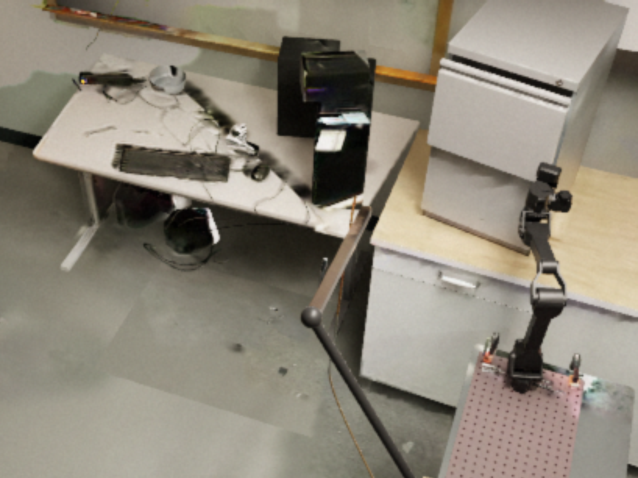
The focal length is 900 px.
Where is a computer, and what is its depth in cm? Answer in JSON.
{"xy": [343, 181], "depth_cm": 324.0}
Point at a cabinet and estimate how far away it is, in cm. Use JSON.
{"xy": [384, 256], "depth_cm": 305.6}
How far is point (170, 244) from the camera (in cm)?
411.3
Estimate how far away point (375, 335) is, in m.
3.347
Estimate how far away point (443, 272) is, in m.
2.993
